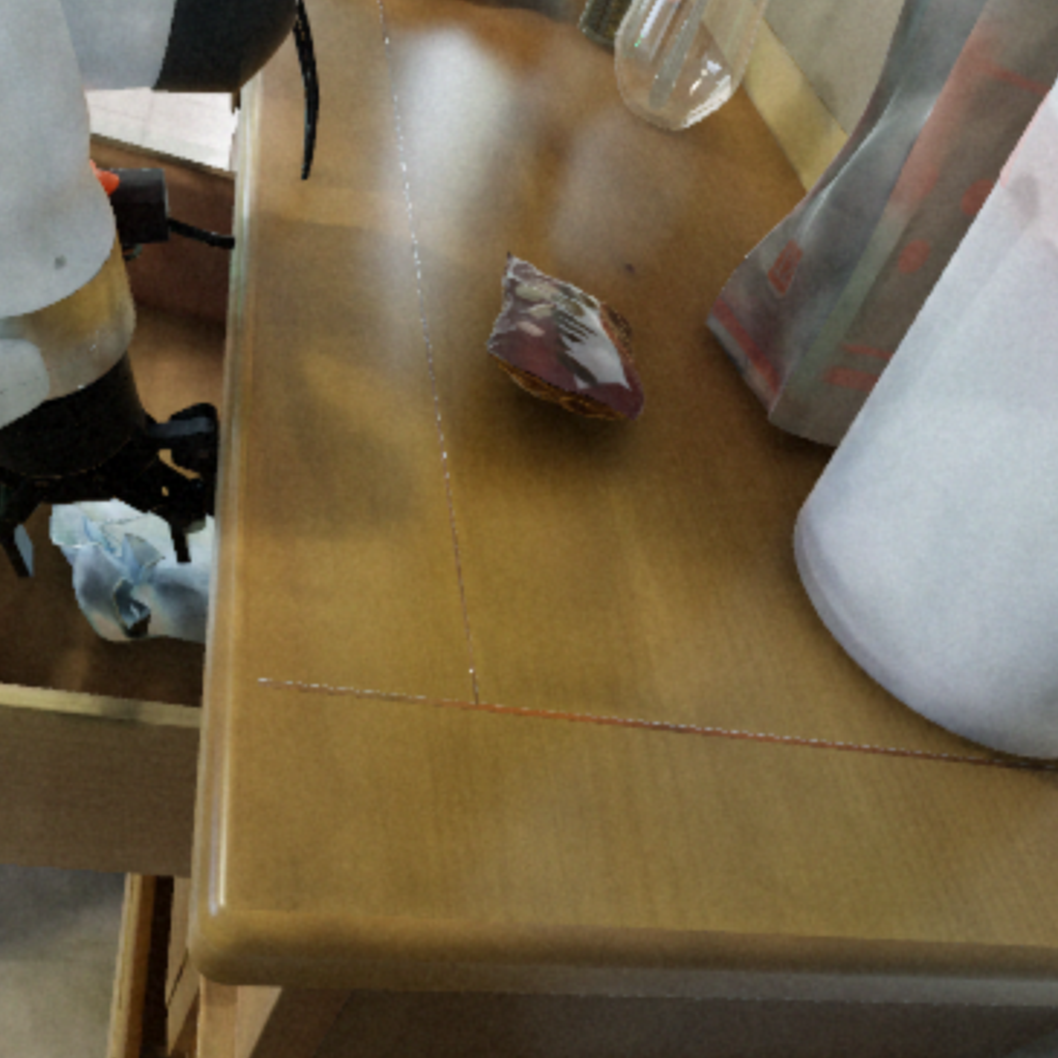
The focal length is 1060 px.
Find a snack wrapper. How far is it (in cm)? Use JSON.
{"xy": [578, 346], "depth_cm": 44.0}
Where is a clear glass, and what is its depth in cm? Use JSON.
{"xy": [702, 33], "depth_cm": 67.5}
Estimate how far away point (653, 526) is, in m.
0.443
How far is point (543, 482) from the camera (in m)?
0.439
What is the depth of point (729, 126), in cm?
78.5
